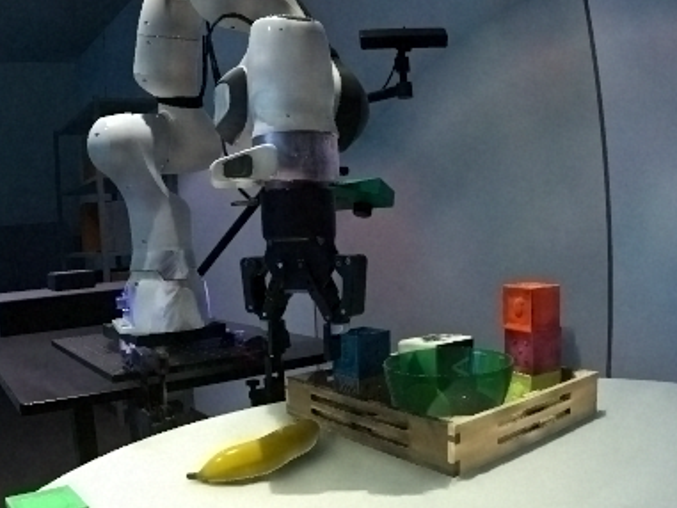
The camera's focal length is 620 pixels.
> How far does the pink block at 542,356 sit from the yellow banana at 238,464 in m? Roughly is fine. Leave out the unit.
0.40
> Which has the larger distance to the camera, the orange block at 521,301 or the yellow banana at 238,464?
orange block
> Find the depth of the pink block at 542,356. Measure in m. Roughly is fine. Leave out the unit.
0.74
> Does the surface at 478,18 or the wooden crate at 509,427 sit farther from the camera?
surface at 478,18
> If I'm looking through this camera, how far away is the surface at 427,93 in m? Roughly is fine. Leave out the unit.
1.85
